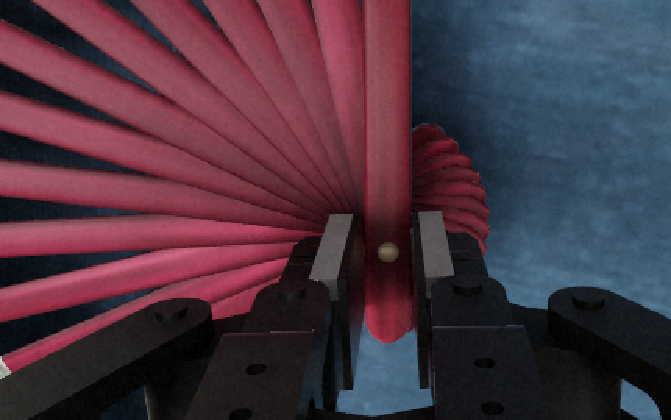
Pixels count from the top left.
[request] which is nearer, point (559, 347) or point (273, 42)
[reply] Point (559, 347) is closer.
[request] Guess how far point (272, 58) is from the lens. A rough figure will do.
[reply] Approximately 15 cm.
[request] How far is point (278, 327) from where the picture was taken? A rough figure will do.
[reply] 11 cm from the camera.
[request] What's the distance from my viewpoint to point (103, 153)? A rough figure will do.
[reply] Its depth is about 17 cm.
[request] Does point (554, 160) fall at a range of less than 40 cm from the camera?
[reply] yes
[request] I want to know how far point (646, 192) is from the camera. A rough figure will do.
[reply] Estimated at 17 cm.
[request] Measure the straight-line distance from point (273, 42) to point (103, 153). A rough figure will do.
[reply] Around 5 cm.
